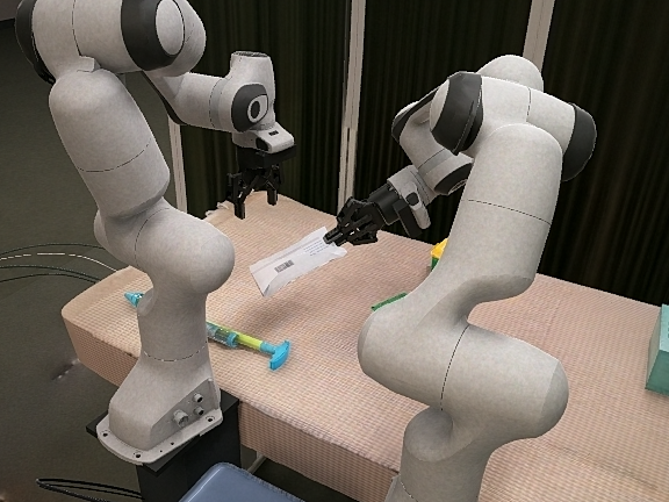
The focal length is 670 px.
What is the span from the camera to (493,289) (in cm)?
75.9

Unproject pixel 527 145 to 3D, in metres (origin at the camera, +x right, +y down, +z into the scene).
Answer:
(0.220, -0.119, 0.756)

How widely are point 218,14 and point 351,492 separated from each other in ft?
4.556

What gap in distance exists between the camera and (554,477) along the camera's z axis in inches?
42.98

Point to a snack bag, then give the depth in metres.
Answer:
(271, 275), 1.329 metres

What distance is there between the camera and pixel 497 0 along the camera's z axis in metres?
1.740

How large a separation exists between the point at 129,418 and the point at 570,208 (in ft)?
4.617

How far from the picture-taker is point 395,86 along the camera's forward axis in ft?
6.756

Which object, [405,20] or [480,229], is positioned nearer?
[480,229]

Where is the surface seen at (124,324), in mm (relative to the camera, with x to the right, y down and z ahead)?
(-442, 155, 1405)

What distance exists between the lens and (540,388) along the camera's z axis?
723 mm

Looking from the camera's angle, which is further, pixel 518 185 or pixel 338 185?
pixel 338 185

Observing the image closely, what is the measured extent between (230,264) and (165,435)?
33.6cm

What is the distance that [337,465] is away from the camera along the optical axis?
117.5cm

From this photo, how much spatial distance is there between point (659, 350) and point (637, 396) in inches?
4.02

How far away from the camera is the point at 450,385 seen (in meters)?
0.753

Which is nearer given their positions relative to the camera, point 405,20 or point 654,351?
point 654,351

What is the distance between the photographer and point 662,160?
188.3 cm
